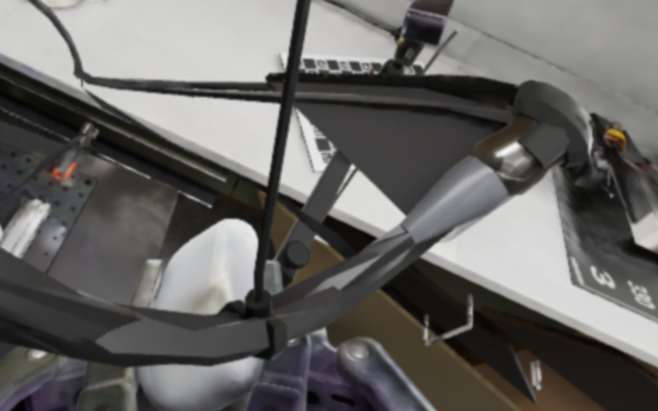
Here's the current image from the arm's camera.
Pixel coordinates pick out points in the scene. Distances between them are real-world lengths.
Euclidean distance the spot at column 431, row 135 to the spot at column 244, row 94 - 10.5 centimeters
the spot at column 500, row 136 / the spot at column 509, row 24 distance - 123.2 centimeters
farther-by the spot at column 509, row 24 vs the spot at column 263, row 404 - 106.8 centimeters
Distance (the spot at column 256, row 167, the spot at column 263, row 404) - 73.7 centimeters
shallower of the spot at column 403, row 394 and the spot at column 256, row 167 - The spot at column 403, row 394
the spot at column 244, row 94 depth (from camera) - 20.4 centimeters
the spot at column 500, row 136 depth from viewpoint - 11.2 centimeters
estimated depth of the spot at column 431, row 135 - 12.9 centimeters
